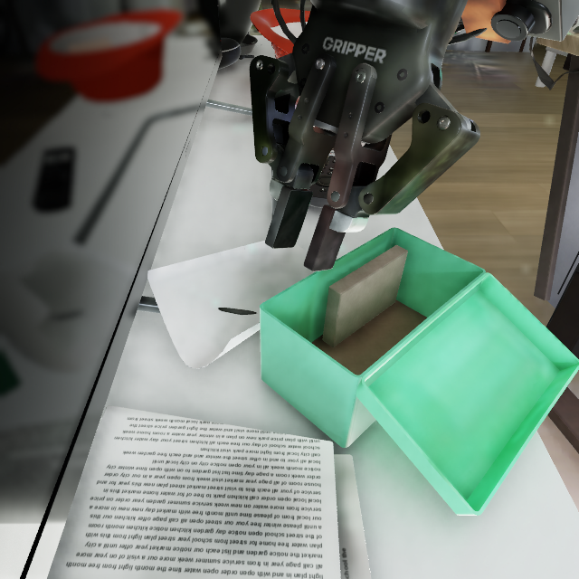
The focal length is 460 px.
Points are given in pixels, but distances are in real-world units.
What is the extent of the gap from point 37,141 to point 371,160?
0.154 metres

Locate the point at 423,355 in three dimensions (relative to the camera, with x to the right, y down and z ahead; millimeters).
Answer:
(79, 39, 270)

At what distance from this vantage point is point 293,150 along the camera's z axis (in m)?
0.252

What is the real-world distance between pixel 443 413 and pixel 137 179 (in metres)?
0.239

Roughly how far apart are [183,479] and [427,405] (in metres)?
0.133

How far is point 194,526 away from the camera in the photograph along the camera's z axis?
0.692ft

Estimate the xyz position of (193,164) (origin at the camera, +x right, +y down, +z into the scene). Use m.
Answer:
(-0.120, -0.156, 0.573)

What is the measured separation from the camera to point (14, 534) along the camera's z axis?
0.515ft

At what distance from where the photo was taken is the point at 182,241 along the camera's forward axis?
43.8cm

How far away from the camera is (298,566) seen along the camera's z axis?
0.655 feet

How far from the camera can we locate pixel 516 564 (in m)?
0.226

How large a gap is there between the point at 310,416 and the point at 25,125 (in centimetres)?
20.9

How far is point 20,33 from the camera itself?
0.167m

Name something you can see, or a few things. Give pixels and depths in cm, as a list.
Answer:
- green box (419,355): 26.9 cm

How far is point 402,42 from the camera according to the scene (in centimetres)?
20.9

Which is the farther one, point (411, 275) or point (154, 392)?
point (411, 275)

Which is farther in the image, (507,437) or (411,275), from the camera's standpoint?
(411,275)

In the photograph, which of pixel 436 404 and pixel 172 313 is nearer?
pixel 436 404
